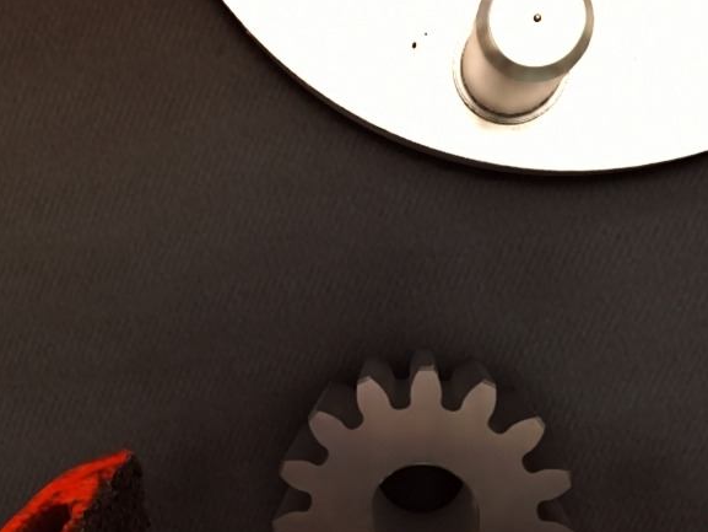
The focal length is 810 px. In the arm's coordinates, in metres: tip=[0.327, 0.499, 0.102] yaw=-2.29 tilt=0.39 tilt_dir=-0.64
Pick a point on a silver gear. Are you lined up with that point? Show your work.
Silver gear: pixel (399, 428)
Going straight down, the gripper lands at: (422, 432)
Offset right in the image ≈ -0.003 m
Offset up in the image ≈ 0.007 m
Image right, in the arm's axes = (cos(yaw), sin(yaw)) = (cos(-2.29), sin(-2.29)) = (-0.659, -0.752)
Image up, in the arm's axes = (-sin(yaw), cos(yaw)) = (0.752, -0.659)
Move = offset right · image right + offset up · image up = -0.003 · (-0.659, -0.752) + 0.007 · (0.752, -0.659) = (0.007, -0.002) m
Goal = tip + move = (0.327, 0.499) + (0.007, -0.002) = (0.334, 0.497) m
Length of the move = √(0.007² + (-0.002)²) = 0.007 m
Lined up (within 0.02 m)? 0.007 < 0.02, so yes
